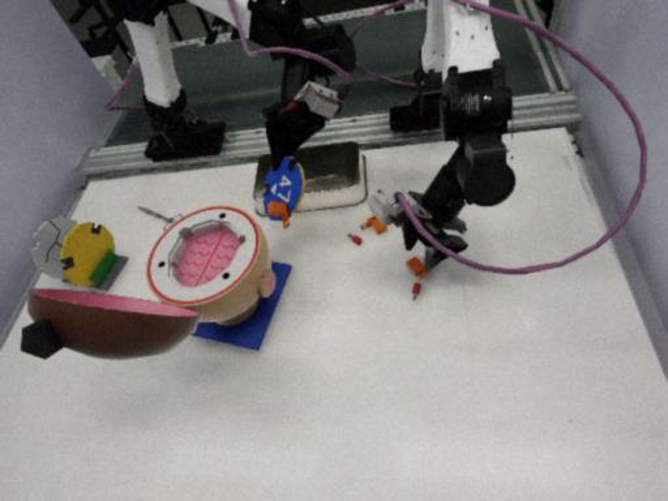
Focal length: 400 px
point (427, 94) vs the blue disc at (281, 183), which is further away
Point (427, 94).
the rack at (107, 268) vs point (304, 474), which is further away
The rack at (107, 268).
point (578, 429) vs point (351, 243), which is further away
Point (351, 243).
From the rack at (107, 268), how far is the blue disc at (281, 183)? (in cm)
41.4 centimetres.
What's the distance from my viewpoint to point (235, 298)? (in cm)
58.4 centimetres.
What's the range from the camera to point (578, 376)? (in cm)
56.1 centimetres.
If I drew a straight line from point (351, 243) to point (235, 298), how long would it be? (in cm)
26.5 centimetres.
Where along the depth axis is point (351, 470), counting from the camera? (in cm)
54.8 centimetres.
